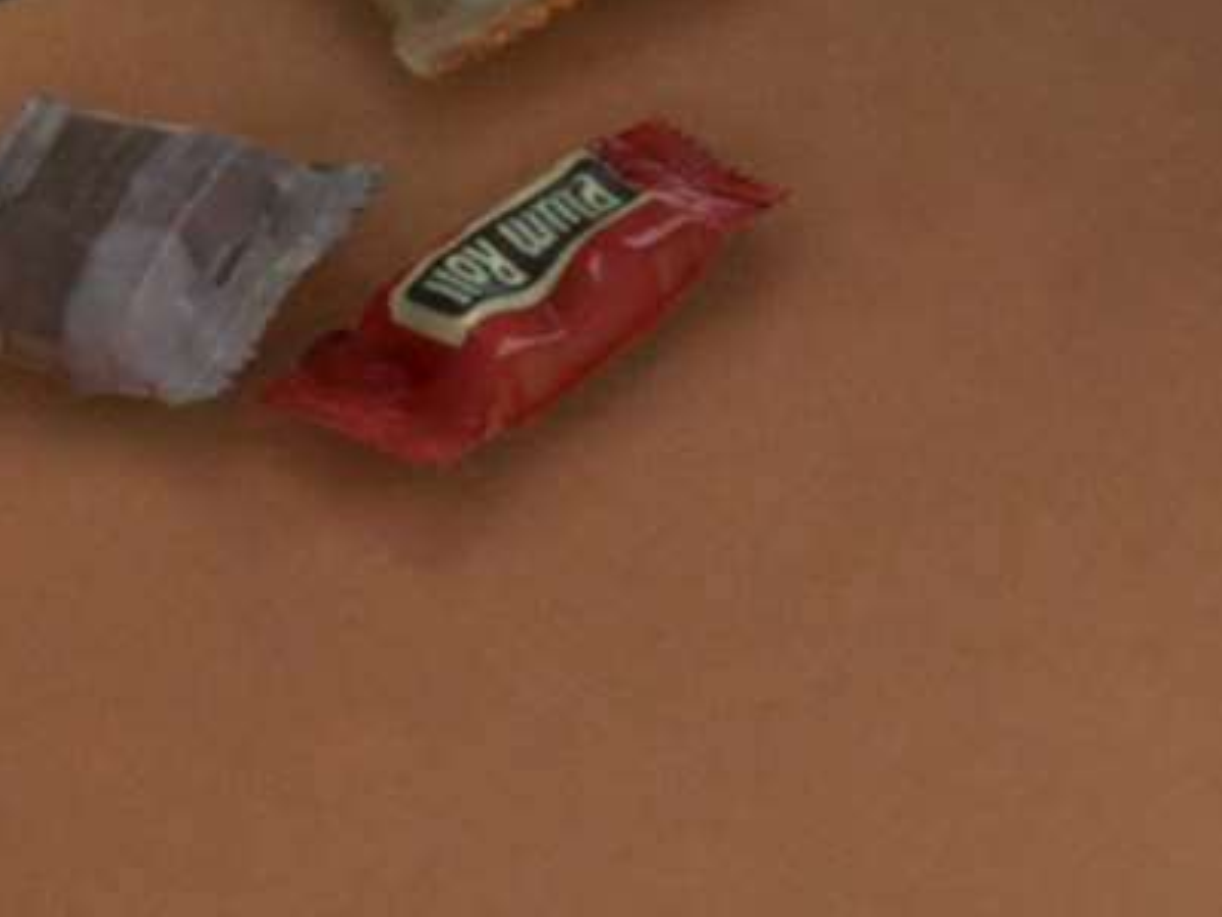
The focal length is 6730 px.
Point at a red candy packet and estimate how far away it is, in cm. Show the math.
Location: (429, 377)
Edges: (466, 220), (586, 378)
Span in the image = √((586 − 466)² + (378 − 220)²) = 198 px
Physical span ≈ 2.4 cm
Depth = focal length × physical span / span in the image = 6730 × 2.4 / 198 = 81.6 cm
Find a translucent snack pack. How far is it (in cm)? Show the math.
Location: (62, 191)
Edges: (83, 394), (140, 121)
Span in the image = √((140 − 83)² + (394 − 121)²) = 279 px
Physical span ≈ 3.4 cm
Depth = focal length × physical span / span in the image = 6730 × 3.4 / 279 = 82.0 cm
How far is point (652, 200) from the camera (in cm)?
78.3
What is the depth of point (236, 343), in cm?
78.1
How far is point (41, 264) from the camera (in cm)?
78.6
